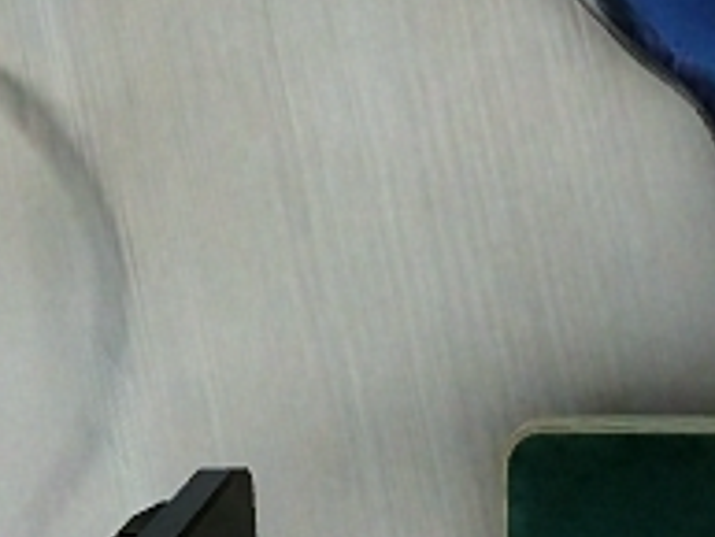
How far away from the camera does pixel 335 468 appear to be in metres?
0.25

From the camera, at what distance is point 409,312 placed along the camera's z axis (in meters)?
0.25

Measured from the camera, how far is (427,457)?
0.24 meters

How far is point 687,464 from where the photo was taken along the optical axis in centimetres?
20.1

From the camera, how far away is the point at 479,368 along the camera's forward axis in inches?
9.56

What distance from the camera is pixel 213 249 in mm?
259
